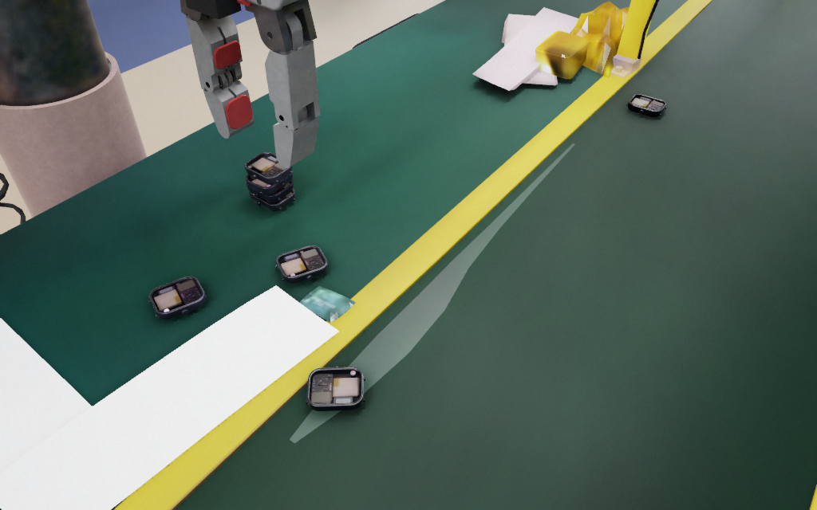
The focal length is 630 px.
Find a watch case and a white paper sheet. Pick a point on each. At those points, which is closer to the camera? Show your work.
Watch case: at (645, 107), depth ≈ 84.5 cm
White paper sheet: at (211, 369), depth ≈ 51.8 cm
Depths: 51.8 < 84.5
Closer: white paper sheet
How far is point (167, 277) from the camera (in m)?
0.603
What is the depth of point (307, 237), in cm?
64.8
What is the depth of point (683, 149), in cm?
78.3
